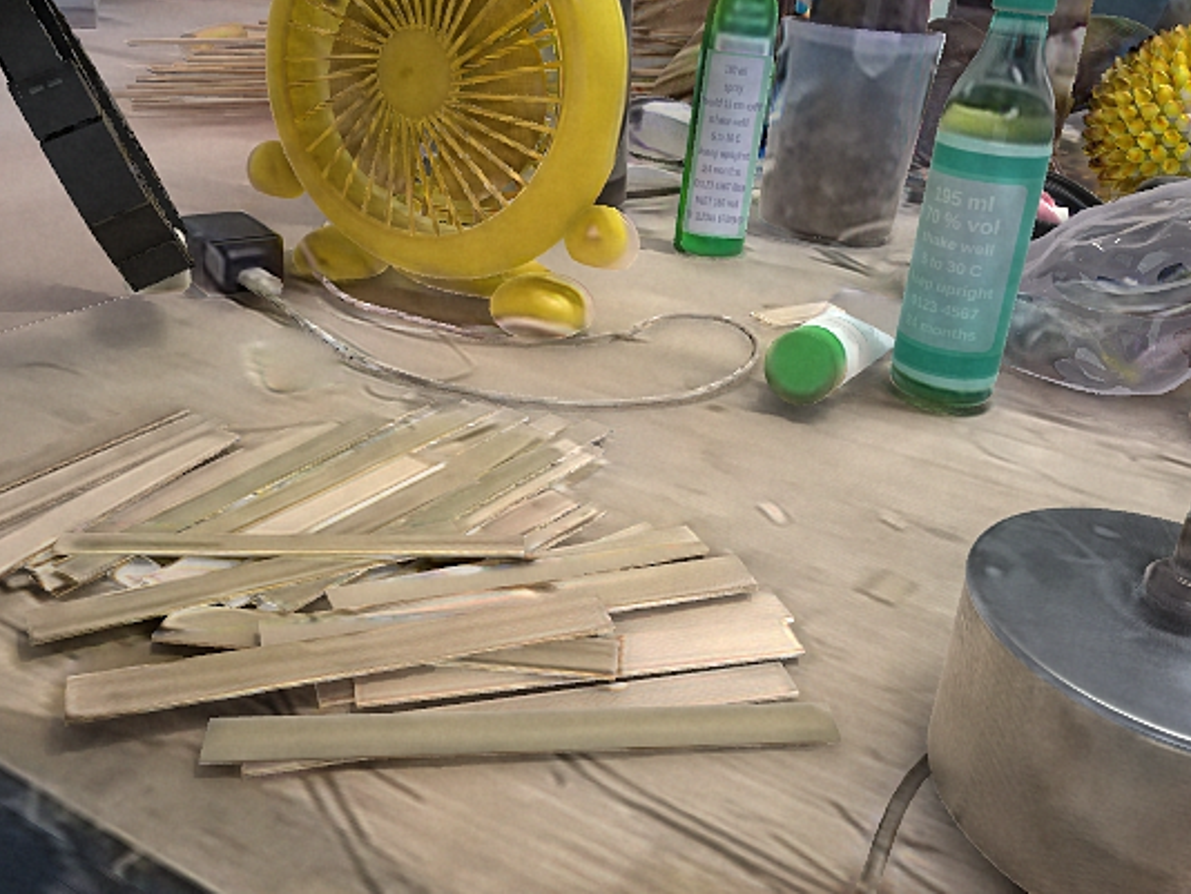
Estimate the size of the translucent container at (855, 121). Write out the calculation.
True span ≈ 13.8 cm
Edges: (837, 240), (863, 29)
Span in pixels = sqrt((863 - 837)^2 + (240 - 29)^2) = 213 px
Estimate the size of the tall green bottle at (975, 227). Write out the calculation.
True span ≈ 17.3 cm
Edges: (939, 404), (1021, 13)
Span in pixels = sqrt((1021 - 939)^2 + (404 - 13)^2) = 400 px
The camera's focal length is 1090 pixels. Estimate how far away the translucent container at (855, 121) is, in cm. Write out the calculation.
Distance = focal length * true span / span in pixels = 1090 * 13.8 / 213 = 70.6 cm
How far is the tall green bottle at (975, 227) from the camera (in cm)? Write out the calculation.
Distance = focal length * true span / span in pixels = 1090 * 17.3 / 400 = 47.1 cm
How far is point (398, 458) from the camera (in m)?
0.403
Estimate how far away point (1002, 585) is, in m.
0.265
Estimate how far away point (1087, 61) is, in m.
1.293
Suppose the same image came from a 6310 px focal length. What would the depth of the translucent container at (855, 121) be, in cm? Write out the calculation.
Distance = focal length * true span / span in pixels = 6310 * 13.8 / 213 = 408.8 cm
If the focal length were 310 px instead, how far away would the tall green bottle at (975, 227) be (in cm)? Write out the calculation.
Distance = focal length * true span / span in pixels = 310 * 17.3 / 400 = 13.4 cm
